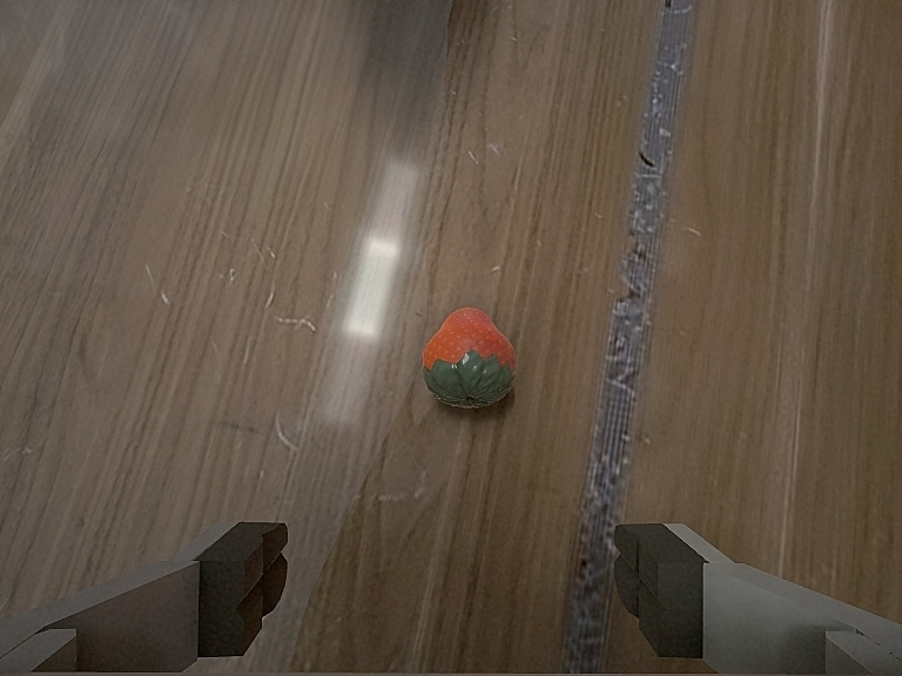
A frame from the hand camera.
### How far sideways, vertically and forward or back is the spot at (762, 568) from the tool tip?
The fingertips need to go 16 cm to the right, 6 cm down and 9 cm forward.

### Measure how far the spot at (859, 274) sits above or below the gripper's centerline in the wrist view.
Go 9 cm up.

### Give the distance from the end effector fingertips to the spot at (668, 332).
17 cm away.

### Looking at the image, how far left or right of the fingertips is the spot at (859, 274)?
Estimate: 24 cm to the right.

### How far must I push the gripper forward so the fingertips line up with the spot at (859, 274)?
Estimated 11 cm.

